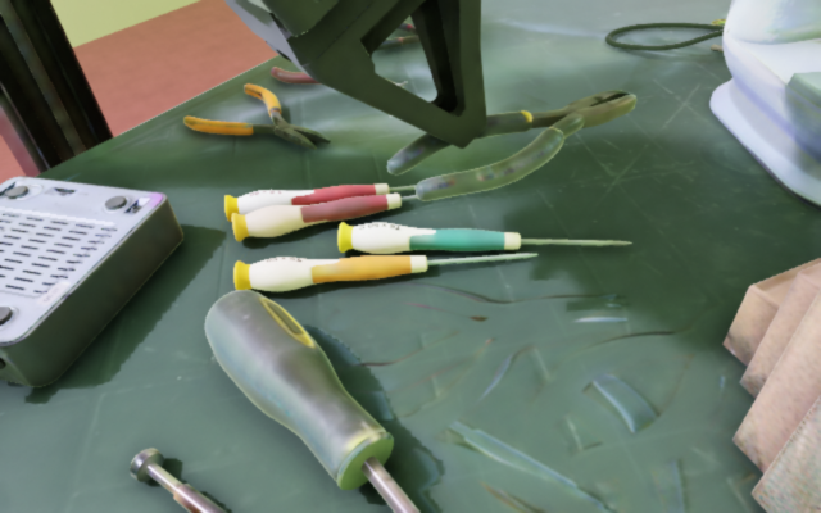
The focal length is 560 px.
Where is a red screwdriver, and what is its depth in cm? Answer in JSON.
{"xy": [293, 217], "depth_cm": 27.6}
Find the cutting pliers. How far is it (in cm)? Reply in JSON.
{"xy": [522, 162], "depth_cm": 19.8}
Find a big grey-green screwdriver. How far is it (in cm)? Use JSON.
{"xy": [302, 400], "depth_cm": 18.0}
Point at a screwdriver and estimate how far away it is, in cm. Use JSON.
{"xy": [322, 271], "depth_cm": 24.6}
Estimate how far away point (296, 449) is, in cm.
19.3
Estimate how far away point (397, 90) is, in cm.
18.4
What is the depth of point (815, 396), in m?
0.149
